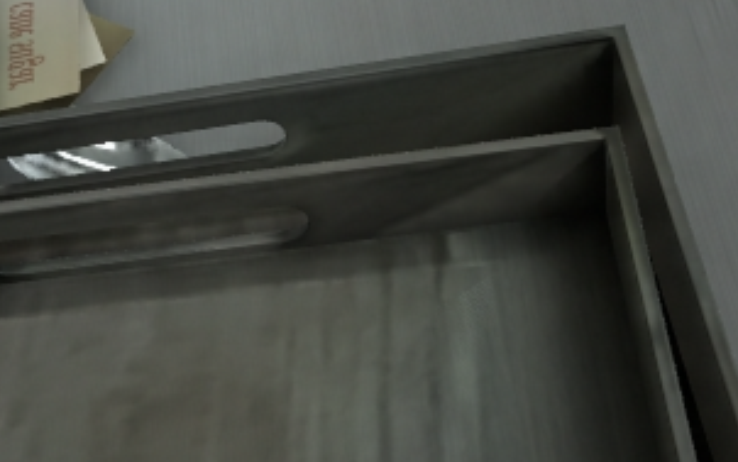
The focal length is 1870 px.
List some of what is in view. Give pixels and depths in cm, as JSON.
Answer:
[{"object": "packet", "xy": [42, 67], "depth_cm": 66.4}]

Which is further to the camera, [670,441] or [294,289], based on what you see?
[294,289]

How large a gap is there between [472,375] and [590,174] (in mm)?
68

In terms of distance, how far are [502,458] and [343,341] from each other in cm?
5.9

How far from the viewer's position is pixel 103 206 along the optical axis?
0.52m

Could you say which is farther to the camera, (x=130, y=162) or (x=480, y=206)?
(x=130, y=162)

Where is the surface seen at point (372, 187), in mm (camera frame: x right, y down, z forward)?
(1, -12, 524)

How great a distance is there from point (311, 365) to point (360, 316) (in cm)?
2.1

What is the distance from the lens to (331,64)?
2.187 ft

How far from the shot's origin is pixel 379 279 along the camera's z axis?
0.53 metres

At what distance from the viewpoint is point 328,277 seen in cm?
53.3

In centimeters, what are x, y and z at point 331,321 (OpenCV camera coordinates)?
(-1.1, 2.5, 52.3)

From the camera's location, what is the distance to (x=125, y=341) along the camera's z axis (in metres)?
0.52

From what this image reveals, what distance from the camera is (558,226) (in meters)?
0.54

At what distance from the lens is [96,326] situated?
52.8 centimetres

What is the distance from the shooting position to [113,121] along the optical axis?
0.54 metres

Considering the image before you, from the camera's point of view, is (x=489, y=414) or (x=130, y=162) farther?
(x=130, y=162)

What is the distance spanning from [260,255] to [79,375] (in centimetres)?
6.3
